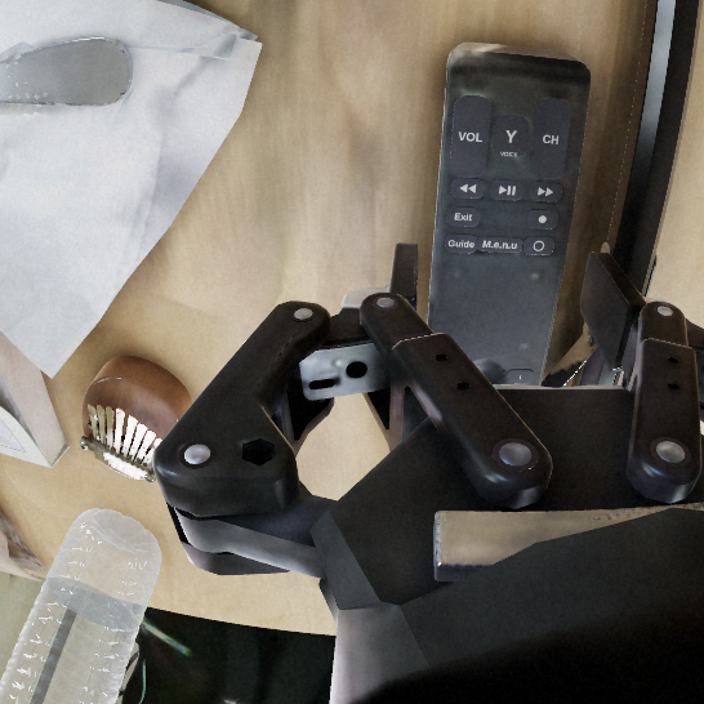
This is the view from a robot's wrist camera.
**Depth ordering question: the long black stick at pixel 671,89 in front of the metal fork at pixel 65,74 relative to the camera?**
Yes.

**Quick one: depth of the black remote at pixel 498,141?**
Approx. 14.7 centimeters.

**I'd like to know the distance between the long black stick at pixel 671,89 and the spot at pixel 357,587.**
Approx. 15.3 centimeters.

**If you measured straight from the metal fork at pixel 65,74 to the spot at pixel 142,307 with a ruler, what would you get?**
Approx. 10.0 centimeters.

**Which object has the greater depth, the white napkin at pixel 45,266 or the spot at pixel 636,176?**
The white napkin at pixel 45,266.

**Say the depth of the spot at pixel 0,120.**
Approx. 16.3 centimeters.

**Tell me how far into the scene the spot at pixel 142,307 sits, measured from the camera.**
Approx. 21.6 centimeters.

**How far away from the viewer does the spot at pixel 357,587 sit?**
Approx. 6.6 centimeters.

